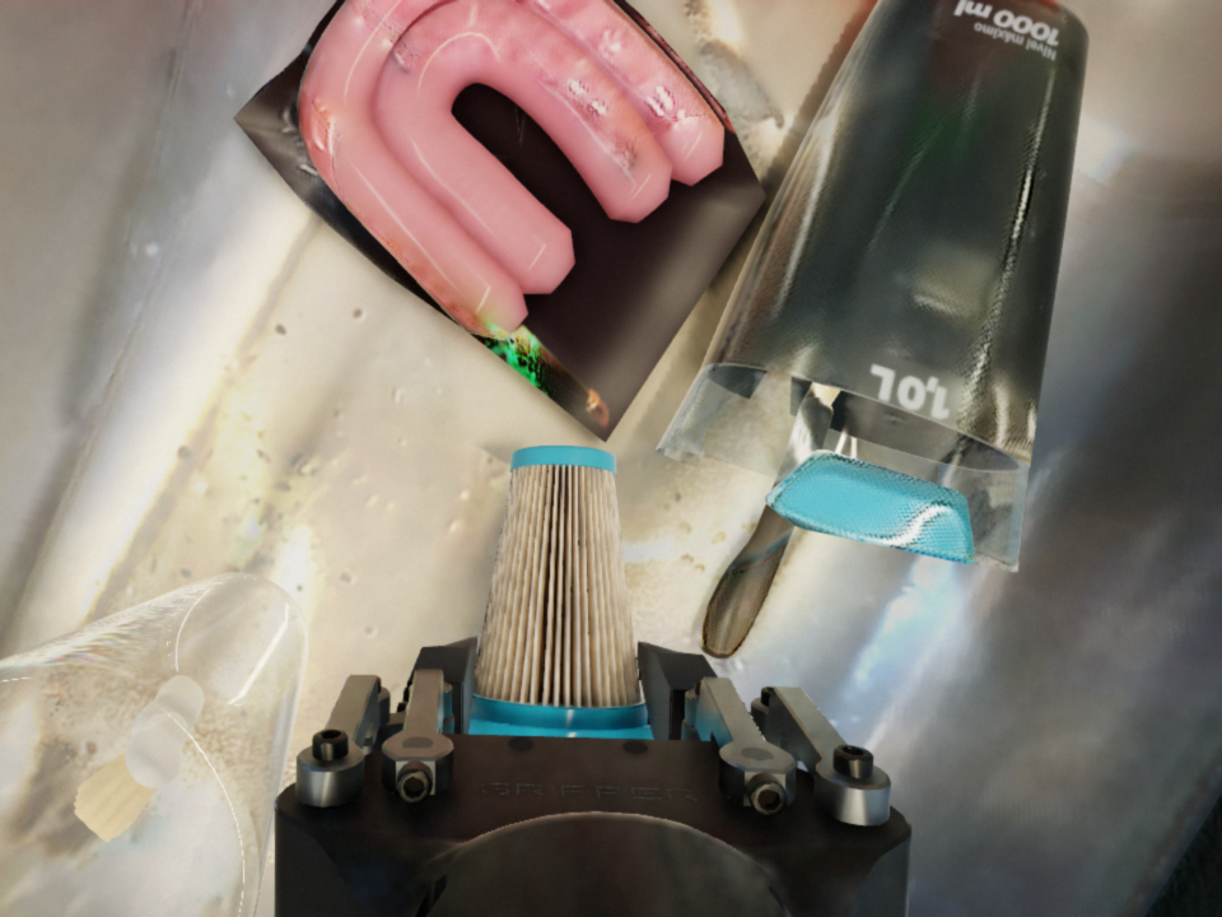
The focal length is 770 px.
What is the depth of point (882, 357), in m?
0.227
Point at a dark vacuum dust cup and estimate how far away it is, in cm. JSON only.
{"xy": [908, 152], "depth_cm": 23.9}
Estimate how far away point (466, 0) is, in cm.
25.3
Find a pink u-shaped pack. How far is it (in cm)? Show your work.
Location: (605, 148)
Edge pixels: (333, 5), (705, 290)
Size in the image = √((705 - 333)² + (290 - 5)²) = 469 px
Actual size ≈ 15.7 cm
Distance = focal length · actual size / size in the image = 770 · 15.7 / 469 = 25.8 cm
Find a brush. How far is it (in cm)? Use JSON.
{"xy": [154, 760], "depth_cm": 12.9}
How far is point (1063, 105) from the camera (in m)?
0.245
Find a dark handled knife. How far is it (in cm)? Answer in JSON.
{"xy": [756, 575], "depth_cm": 28.8}
